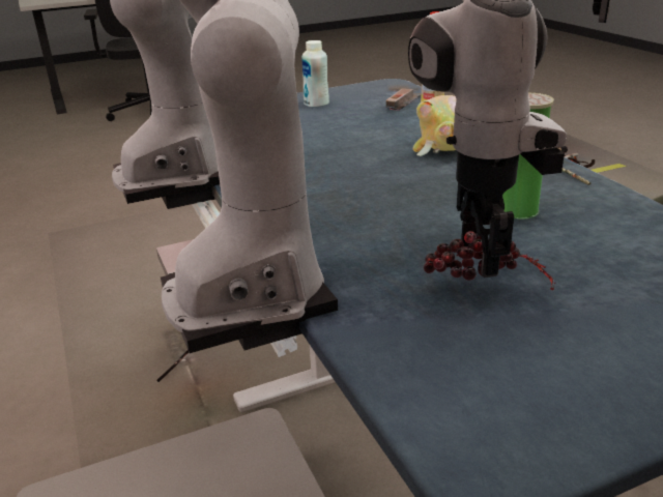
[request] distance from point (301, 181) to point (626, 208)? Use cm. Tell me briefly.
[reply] Estimated: 60.8 centimetres.
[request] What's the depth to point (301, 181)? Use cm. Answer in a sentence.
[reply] It's 83.7 centimetres away.
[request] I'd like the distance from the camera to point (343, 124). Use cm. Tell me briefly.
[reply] 157.5 centimetres from the camera.
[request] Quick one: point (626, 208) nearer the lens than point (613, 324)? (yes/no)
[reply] No.
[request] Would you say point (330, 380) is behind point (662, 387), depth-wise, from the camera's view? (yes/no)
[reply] Yes.
